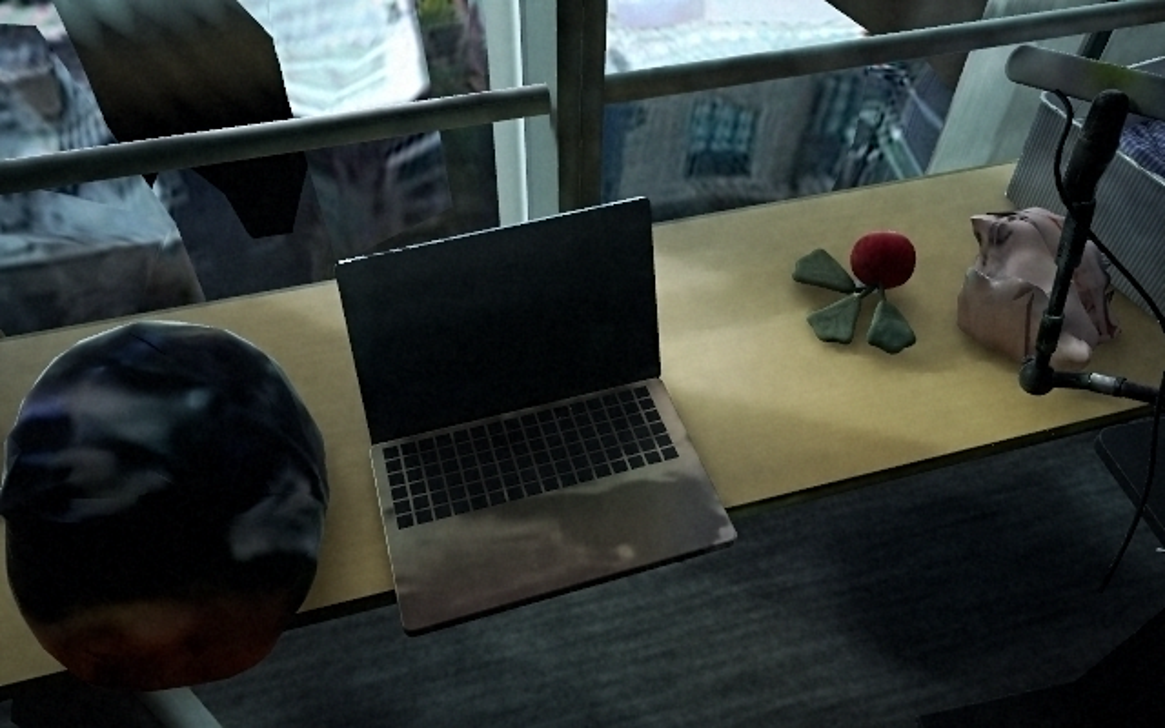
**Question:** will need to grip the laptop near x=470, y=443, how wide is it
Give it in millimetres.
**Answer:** 336

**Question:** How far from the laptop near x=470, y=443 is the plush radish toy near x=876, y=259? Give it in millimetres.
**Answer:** 538

